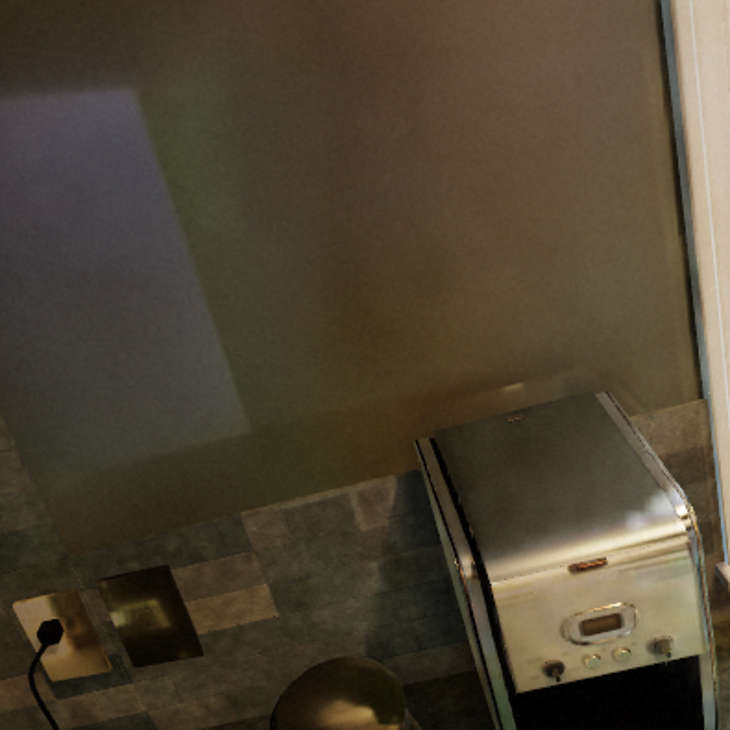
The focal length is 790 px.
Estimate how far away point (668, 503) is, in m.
0.62
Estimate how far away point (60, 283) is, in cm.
77.7
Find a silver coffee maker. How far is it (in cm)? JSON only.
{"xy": [597, 579], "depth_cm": 60.6}
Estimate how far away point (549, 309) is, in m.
0.79
